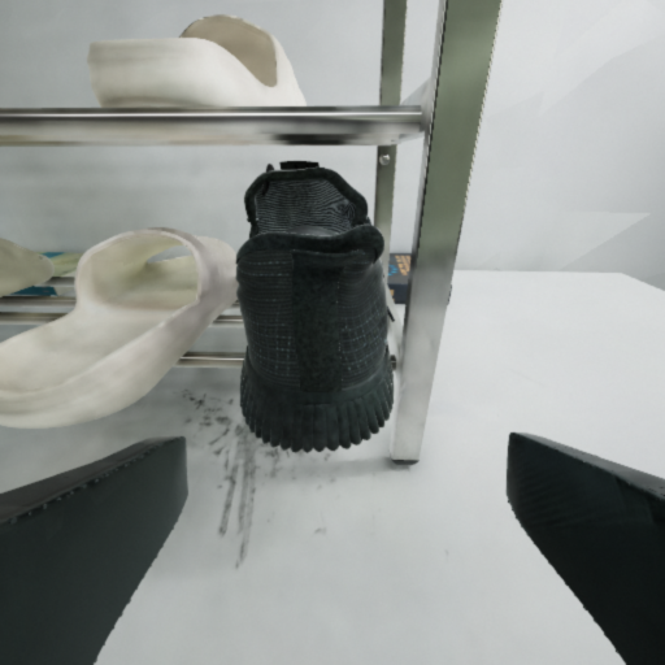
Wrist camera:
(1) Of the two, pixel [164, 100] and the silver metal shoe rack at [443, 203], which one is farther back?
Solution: pixel [164, 100]
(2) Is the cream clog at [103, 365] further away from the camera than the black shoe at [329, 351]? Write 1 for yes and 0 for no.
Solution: 1
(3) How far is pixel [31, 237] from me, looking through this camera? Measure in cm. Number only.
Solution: 63.8
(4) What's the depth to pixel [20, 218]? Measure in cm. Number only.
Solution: 62.1
